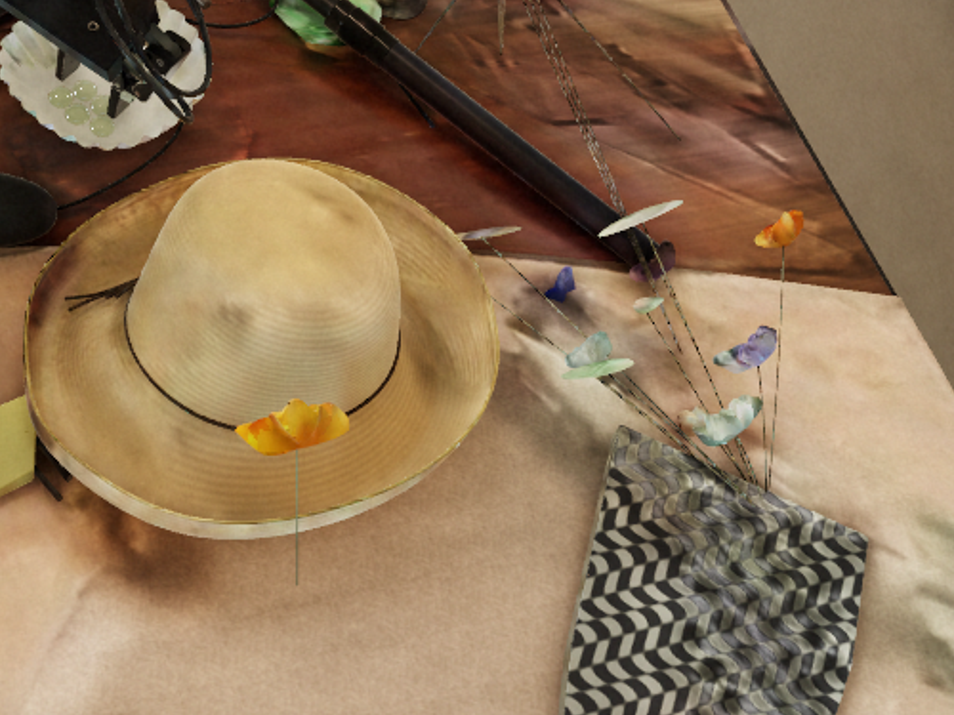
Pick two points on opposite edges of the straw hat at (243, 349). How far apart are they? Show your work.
Real span ≈ 32.4 cm
Edge pixels: (25, 394), (491, 300)
Span in pixels = sqrt((491 - 25)^2 + (394 - 300)^2) = 475 px
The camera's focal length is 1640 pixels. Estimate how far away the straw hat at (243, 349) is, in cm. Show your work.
Depth = focal length * real span / span in pixels = 1640 * 32.4 / 475 = 111.9 cm
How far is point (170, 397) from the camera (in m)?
1.030
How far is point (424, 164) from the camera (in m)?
1.262
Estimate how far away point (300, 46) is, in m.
1.307
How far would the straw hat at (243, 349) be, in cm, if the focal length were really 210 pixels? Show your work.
Depth = focal length * real span / span in pixels = 210 * 32.4 / 475 = 14.3 cm
